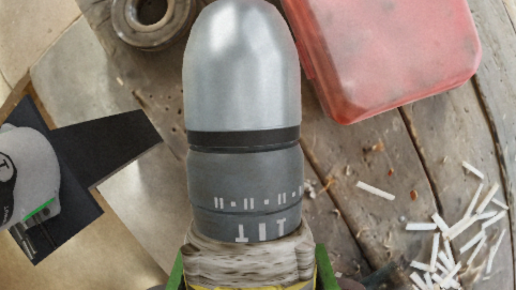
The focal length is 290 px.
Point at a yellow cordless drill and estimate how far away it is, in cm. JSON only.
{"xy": [231, 262], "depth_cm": 9.3}
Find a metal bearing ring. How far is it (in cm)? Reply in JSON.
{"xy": [179, 25], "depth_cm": 32.9}
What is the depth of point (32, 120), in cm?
38.1
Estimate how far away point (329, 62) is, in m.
0.285
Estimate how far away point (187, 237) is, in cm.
10.4
